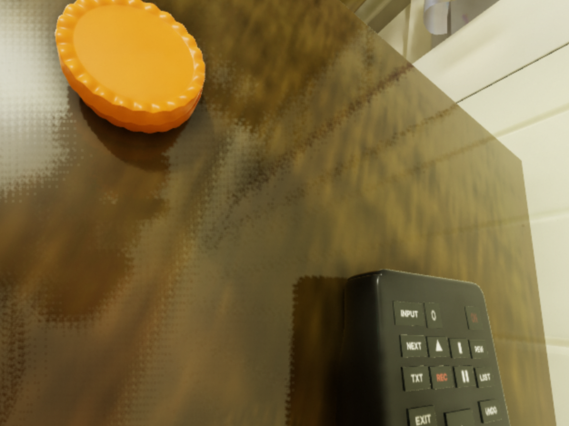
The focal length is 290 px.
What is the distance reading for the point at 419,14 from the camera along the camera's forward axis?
0.45 m

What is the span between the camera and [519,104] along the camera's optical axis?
25.1 cm

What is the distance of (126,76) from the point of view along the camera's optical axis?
0.212 ft

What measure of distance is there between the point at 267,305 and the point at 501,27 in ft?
1.24

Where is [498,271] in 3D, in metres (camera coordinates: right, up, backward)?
(0.111, -0.030, -0.156)

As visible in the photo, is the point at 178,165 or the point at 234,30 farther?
the point at 234,30

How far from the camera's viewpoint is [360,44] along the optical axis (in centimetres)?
14.1

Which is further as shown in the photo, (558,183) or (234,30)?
(558,183)

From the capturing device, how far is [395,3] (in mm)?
548

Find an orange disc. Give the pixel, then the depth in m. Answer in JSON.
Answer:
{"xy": [164, 68], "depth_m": 0.070}

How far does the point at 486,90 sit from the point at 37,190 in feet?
1.16

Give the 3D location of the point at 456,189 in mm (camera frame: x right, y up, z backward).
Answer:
(90, 13, -155)

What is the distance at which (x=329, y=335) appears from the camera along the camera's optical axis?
93 mm

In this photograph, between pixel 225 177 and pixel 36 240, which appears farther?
pixel 225 177

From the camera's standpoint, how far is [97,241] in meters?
0.07

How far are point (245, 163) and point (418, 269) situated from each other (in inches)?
3.31

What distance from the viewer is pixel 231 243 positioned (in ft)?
0.27
